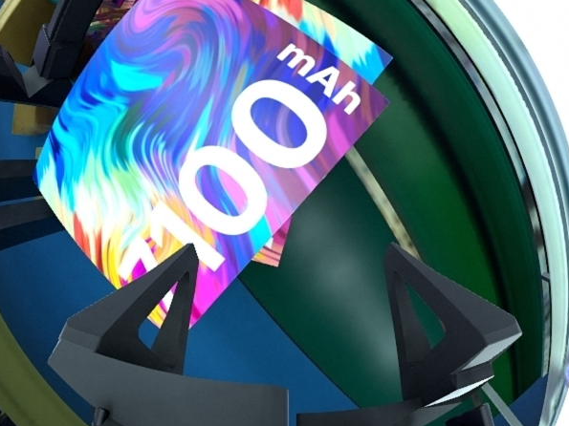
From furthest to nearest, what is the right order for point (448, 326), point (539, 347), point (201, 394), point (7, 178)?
point (539, 347)
point (7, 178)
point (448, 326)
point (201, 394)

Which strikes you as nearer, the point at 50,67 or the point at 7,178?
the point at 7,178

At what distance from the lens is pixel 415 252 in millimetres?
588

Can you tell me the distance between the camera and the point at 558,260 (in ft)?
0.442

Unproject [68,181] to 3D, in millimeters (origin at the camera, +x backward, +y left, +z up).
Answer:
(-190, 220, 33)

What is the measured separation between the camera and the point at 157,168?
7.28 inches

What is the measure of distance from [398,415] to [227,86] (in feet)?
0.731

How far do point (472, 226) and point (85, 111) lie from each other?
2.785ft

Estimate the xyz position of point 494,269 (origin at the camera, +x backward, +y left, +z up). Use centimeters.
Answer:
(-60.0, -67.5, -18.3)

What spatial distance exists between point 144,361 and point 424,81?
2.429ft

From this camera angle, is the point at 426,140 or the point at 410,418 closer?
the point at 410,418

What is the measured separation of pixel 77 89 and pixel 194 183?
6.96 inches

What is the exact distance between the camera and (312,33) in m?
0.196

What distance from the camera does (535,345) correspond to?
0.646 m

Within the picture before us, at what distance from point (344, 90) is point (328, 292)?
0.533m

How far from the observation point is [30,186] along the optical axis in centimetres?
30.9

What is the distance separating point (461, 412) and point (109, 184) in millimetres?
1431

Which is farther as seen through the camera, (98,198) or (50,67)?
(50,67)

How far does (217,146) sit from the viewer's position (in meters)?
0.181

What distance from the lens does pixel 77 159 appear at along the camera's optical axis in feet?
0.611

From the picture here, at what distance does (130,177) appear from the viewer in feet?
0.612

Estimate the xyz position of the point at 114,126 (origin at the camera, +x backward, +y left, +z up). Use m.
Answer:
(-0.181, 0.152, 0.077)

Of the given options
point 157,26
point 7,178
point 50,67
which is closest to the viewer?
point 157,26
